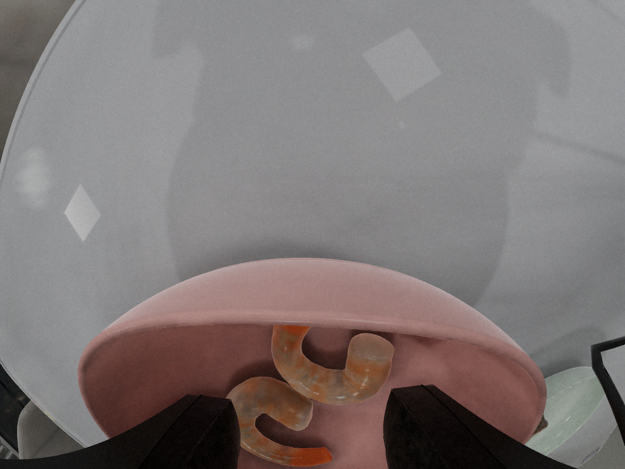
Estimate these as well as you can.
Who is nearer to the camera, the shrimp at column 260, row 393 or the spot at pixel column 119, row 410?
The spot at pixel column 119, row 410.
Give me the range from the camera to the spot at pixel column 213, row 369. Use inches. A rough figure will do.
4 in.
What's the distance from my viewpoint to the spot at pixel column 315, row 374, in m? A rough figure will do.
0.09 m.
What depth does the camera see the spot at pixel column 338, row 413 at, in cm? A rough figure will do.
11 cm.
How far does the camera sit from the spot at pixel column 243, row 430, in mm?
90 mm.
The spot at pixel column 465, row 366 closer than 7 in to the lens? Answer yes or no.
Yes.
